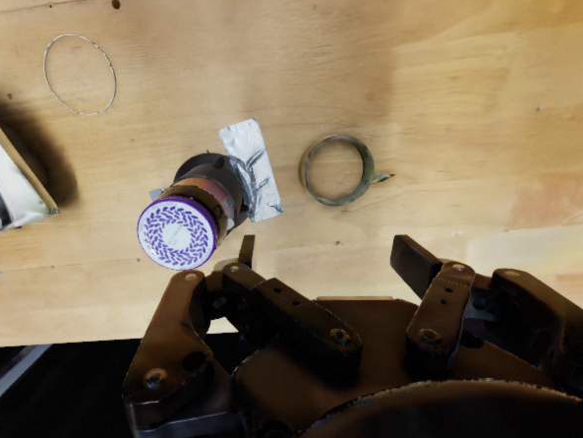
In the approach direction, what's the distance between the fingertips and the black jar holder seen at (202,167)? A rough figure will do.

approx. 5 inches

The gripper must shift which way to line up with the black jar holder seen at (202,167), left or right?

left

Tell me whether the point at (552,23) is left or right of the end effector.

right

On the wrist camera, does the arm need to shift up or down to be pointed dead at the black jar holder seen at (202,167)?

up

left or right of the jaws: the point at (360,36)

right

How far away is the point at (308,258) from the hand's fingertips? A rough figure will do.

approx. 8 inches

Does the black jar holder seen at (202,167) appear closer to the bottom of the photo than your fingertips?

no

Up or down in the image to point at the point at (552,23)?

up

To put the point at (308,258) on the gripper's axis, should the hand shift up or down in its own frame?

down

